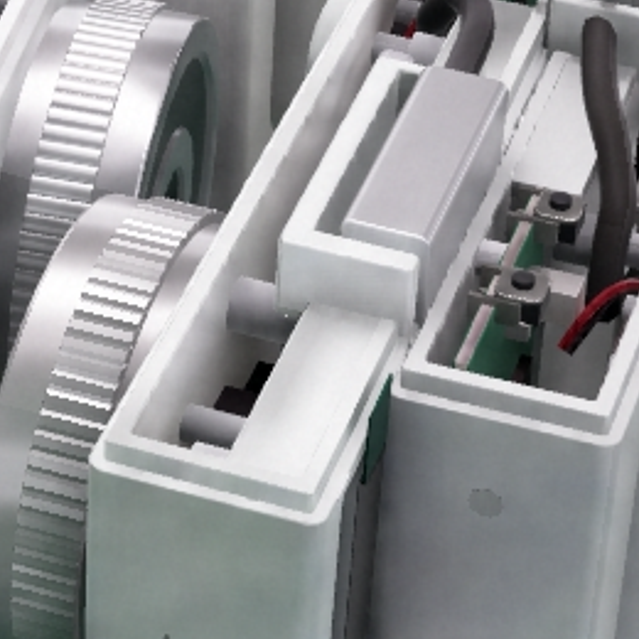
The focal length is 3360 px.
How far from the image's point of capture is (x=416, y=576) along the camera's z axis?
1.052ft

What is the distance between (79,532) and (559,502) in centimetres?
4.5

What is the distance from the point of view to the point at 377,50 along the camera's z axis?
0.359 meters

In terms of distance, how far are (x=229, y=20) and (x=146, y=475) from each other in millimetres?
104

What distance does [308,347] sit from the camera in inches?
12.18

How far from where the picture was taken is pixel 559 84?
0.345 meters

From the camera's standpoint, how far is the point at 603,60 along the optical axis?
0.344 m

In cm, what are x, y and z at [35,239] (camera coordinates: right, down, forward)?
(-2.9, -0.8, 34.7)

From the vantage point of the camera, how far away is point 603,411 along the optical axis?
11.99 inches

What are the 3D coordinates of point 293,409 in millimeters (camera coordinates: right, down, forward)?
(-2, 8, 302)

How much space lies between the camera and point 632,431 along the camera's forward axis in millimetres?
311

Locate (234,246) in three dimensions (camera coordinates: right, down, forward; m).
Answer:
(-0.008, -0.007, 0.320)

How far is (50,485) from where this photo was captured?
1.042 ft

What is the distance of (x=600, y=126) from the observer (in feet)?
1.105
